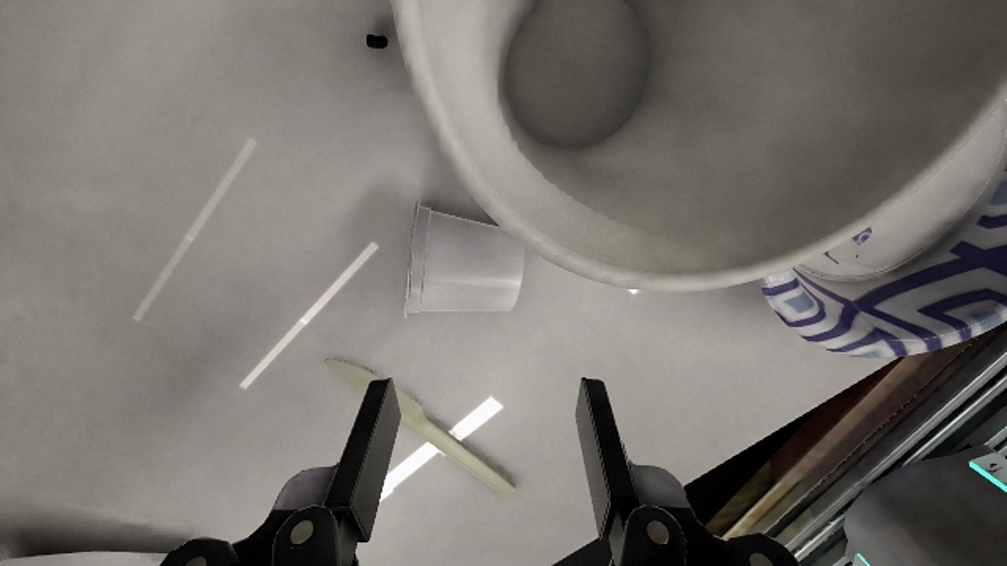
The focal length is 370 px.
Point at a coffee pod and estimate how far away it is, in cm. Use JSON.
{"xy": [472, 253], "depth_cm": 14.3}
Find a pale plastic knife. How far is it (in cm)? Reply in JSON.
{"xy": [452, 444], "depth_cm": 22.8}
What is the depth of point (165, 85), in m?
0.151
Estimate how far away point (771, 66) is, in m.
0.090
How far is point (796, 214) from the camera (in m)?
0.067
